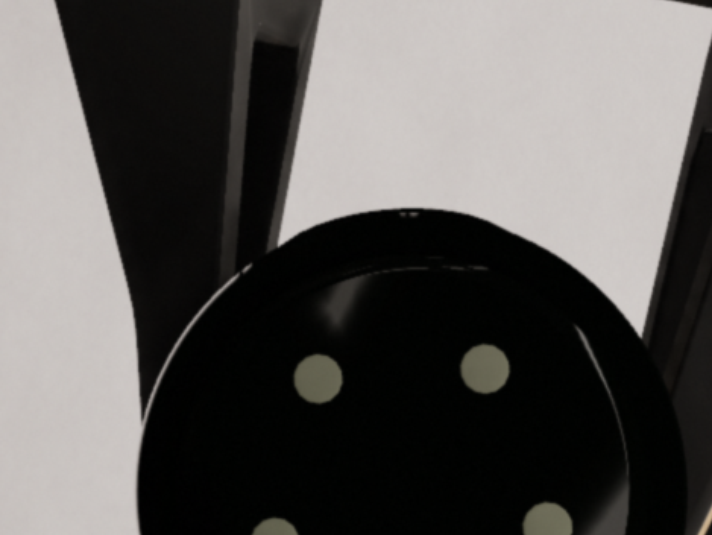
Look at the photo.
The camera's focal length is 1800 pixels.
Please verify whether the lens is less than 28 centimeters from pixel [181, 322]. yes
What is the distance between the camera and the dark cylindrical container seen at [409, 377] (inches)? 5.0 inches
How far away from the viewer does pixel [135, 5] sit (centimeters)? 15.6 centimeters
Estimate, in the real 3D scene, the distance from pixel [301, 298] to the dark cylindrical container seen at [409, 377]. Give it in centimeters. 0.9 centimeters
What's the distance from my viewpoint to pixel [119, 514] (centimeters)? 39.2 centimeters
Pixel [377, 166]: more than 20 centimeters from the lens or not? yes
